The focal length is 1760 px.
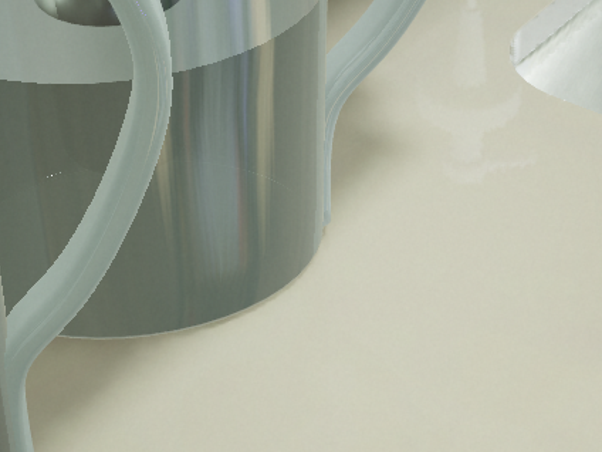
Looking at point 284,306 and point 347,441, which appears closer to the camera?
point 347,441

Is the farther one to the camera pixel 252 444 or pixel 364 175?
pixel 364 175

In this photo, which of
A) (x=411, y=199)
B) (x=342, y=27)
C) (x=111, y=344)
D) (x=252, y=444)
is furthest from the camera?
(x=342, y=27)

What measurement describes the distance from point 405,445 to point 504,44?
269 mm

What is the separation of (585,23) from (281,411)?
0.37 metres

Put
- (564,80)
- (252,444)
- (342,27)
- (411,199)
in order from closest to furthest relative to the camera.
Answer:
(252,444), (411,199), (342,27), (564,80)

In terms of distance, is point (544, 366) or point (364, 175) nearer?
point (544, 366)

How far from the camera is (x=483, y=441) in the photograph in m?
0.64

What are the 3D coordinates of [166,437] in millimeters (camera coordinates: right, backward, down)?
(-49, -640, 77)

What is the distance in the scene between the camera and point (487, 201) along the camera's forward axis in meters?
0.74

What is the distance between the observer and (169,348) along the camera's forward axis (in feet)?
2.22

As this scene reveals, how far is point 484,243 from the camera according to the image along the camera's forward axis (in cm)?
72.2

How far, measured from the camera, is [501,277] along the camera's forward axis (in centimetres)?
70.5

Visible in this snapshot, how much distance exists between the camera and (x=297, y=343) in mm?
677

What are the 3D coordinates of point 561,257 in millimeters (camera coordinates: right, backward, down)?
(106, -714, 13)

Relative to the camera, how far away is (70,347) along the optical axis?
67.8 cm

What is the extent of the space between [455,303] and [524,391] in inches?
2.16

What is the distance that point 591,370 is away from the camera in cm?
66.2

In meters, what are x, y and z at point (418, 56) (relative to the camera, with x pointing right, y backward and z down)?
(0.055, -0.832, -0.080)

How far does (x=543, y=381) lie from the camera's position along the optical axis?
25.91 inches

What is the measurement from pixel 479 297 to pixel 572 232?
5.8 cm

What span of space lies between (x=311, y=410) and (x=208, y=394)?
4.0 cm

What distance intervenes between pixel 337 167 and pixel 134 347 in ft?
0.46
